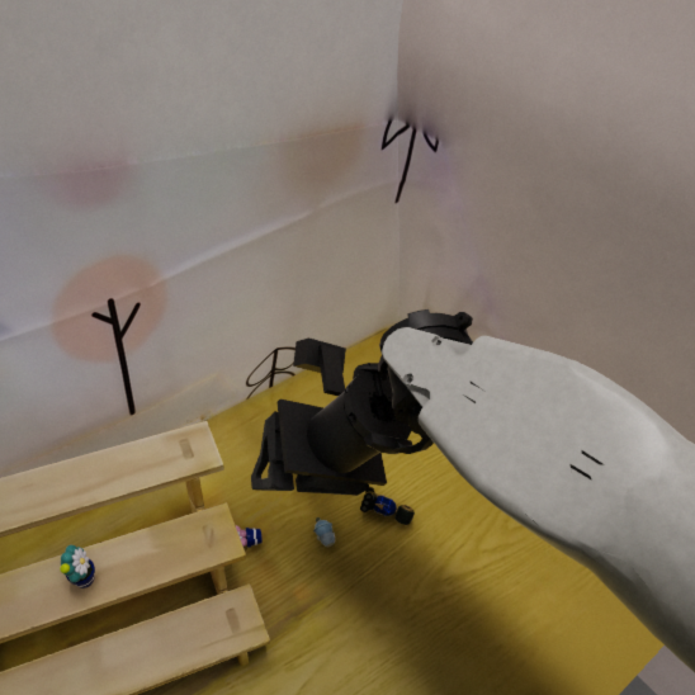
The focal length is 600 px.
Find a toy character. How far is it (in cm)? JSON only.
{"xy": [373, 504], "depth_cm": 70.0}
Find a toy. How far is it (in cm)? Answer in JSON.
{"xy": [81, 566], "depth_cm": 52.0}
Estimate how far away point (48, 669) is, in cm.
55.3
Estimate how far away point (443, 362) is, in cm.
37.3
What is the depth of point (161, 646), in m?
0.57
